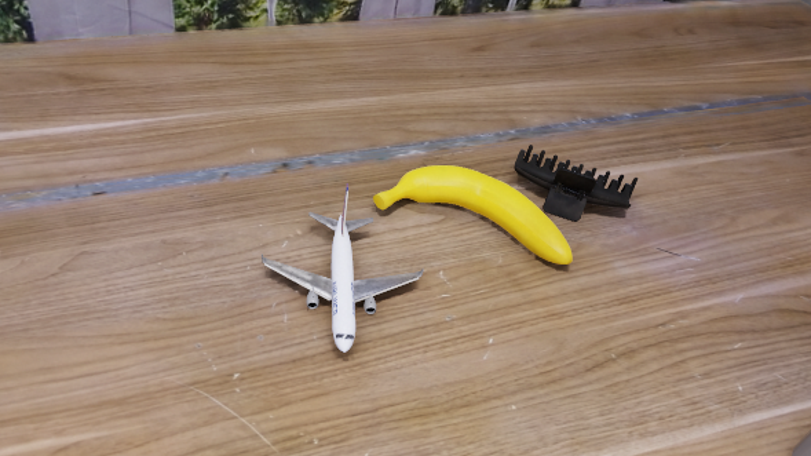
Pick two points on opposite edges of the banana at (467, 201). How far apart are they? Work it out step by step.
Physical span ≈ 14.3 cm
Endpoints: (399, 180), (560, 231)
Span in pixels = √((560 − 399)² + (231 − 180)²) = 169 px
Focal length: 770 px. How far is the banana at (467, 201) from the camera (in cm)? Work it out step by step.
Depth = focal length × physical span ÷ span in pixels = 770 × 14.3 ÷ 169 = 65.2 cm
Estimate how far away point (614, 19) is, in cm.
103.7
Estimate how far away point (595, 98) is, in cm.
87.3
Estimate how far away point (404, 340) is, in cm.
57.3
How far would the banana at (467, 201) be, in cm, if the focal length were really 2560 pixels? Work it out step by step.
Depth = focal length × physical span ÷ span in pixels = 2560 × 14.3 ÷ 169 = 216.6 cm
